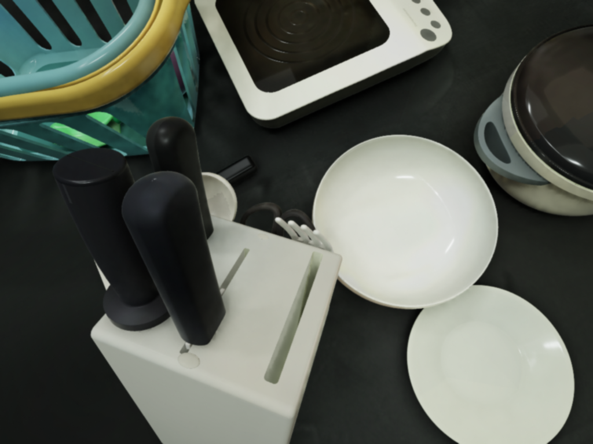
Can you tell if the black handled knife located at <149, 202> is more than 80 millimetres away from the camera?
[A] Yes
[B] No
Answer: B
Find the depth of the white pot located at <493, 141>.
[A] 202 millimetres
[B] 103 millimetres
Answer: A
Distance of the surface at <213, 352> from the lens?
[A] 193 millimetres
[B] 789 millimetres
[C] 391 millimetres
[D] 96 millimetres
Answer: D
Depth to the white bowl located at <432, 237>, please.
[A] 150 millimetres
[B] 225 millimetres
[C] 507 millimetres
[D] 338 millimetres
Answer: B
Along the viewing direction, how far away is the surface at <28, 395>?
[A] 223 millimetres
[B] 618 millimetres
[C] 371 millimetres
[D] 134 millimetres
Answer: A
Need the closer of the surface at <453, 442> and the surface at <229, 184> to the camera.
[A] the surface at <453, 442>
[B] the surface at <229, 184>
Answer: B
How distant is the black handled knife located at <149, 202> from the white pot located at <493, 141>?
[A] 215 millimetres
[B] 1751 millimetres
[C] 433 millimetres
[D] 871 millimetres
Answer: A
